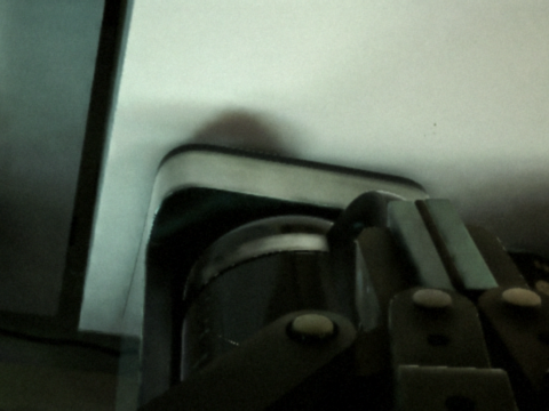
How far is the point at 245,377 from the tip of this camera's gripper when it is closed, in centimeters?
7.0

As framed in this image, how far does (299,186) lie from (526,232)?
0.653ft

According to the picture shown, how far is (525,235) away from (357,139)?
166 millimetres

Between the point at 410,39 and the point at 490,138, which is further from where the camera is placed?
the point at 490,138

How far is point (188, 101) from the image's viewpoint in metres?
0.56

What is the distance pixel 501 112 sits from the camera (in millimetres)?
583

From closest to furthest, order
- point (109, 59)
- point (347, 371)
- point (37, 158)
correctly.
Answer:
point (347, 371)
point (37, 158)
point (109, 59)

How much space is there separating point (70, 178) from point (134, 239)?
0.500 ft

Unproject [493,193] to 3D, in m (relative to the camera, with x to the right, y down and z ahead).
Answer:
(0.159, -0.009, 0.628)

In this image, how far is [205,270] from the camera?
0.55 m

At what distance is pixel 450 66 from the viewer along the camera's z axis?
0.56 m

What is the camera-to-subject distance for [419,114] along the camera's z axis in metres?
0.58

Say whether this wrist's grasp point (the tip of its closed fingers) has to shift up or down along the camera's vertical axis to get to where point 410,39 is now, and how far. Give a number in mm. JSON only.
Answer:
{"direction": "up", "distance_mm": 113}

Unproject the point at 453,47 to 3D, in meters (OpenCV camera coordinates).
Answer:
(0.113, -0.100, 0.548)

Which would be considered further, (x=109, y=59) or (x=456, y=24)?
(x=109, y=59)

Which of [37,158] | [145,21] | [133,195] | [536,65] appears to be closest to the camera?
[145,21]

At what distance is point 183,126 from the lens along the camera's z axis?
22.36 inches

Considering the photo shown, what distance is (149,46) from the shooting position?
0.53 metres

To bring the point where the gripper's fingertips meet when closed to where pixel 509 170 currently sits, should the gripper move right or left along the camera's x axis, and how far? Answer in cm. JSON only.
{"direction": "right", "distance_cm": 14.0}

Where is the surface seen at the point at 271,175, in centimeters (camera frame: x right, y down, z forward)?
(-0.2, -2.0, 56.6)

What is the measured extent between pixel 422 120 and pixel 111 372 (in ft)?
1.48

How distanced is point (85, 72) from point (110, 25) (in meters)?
0.77

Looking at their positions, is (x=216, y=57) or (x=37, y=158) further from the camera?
(x=37, y=158)

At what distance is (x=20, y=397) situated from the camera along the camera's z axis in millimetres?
734

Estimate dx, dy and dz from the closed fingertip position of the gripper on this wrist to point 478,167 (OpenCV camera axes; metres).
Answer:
(0.117, -0.035, 0.443)

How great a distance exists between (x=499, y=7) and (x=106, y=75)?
0.87m

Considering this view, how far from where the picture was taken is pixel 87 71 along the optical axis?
68.3 centimetres
